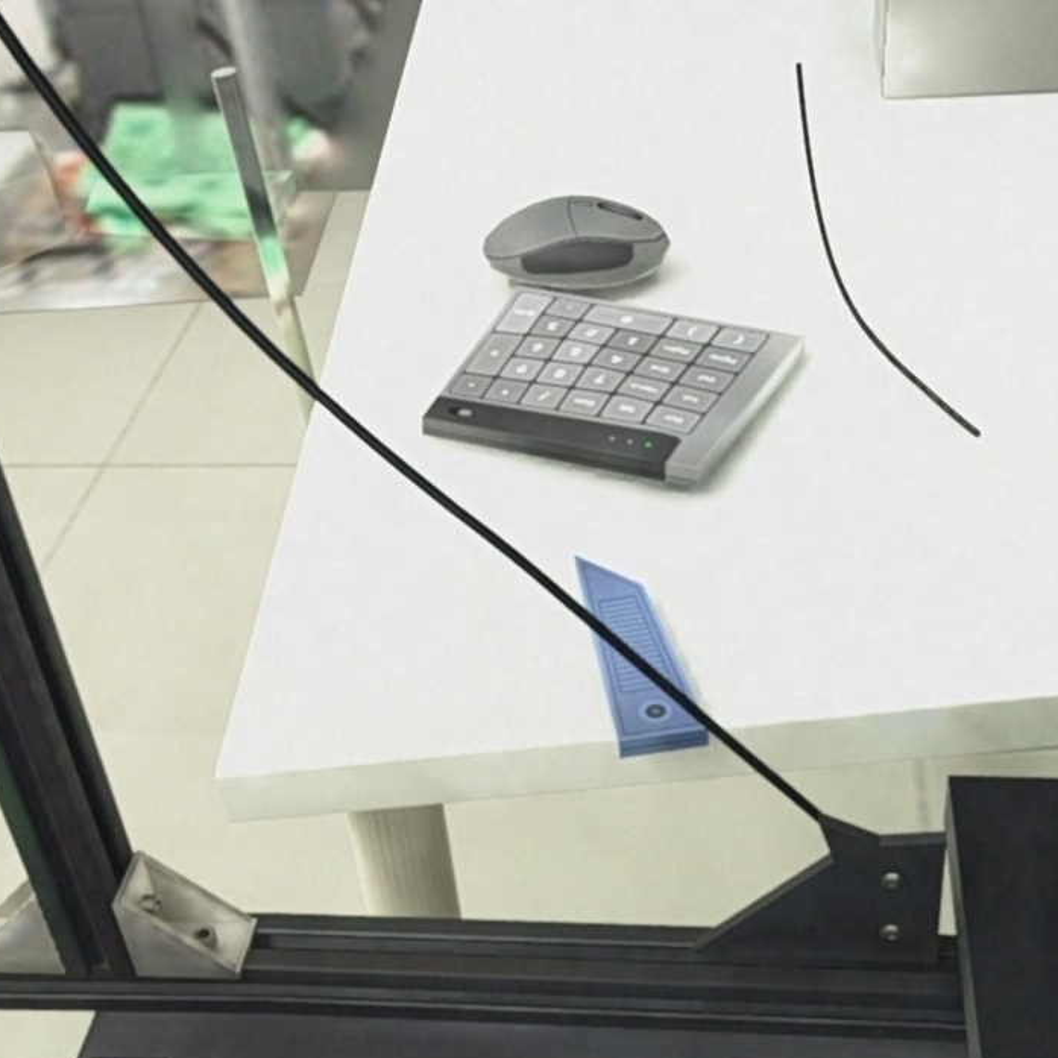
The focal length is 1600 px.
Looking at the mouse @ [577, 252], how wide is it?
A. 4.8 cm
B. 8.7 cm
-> A
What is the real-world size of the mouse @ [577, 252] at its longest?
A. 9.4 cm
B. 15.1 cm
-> A
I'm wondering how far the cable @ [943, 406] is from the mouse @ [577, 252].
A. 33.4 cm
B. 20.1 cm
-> B
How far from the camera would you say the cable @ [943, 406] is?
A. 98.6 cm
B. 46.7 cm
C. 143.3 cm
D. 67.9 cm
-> D
